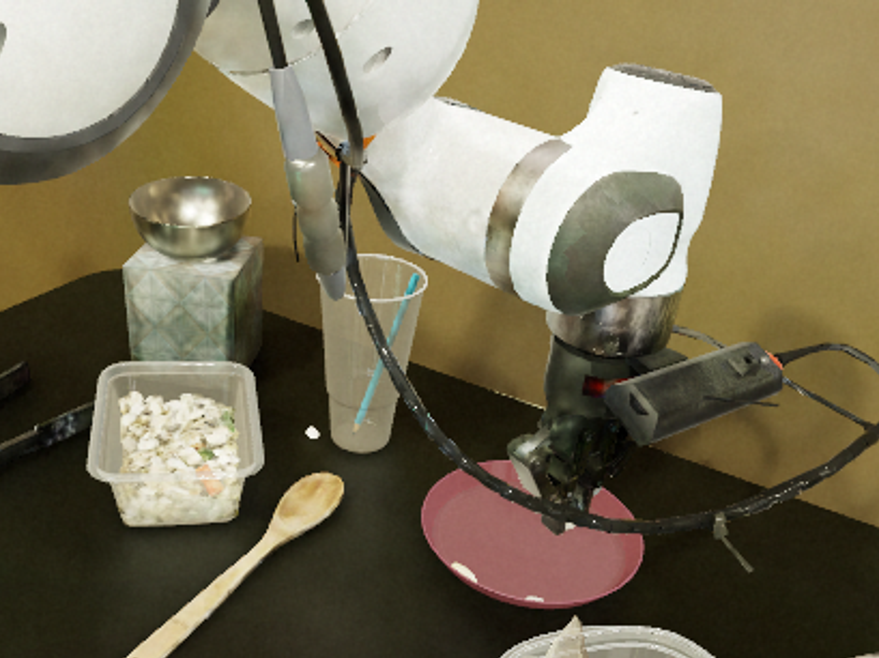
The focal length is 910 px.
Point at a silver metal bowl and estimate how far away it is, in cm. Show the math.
Location: (200, 218)
Endpoints: (131, 218), (249, 218)
Apparent span = 249 − 131 = 118 px
True span ≈ 11.4 cm
Depth = focal length × true span / apparent span = 910 × 11.4 / 118 = 87.9 cm
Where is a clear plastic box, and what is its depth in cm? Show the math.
Location: (134, 493)
Endpoints: (90, 444), (262, 444)
Apparent span = 262 − 90 = 172 px
True span ≈ 13.9 cm
Depth = focal length × true span / apparent span = 910 × 13.9 / 172 = 73.5 cm
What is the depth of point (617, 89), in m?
0.534
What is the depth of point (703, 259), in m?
0.813
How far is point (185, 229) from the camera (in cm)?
86.9
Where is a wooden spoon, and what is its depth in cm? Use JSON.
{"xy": [295, 512], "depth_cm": 78.0}
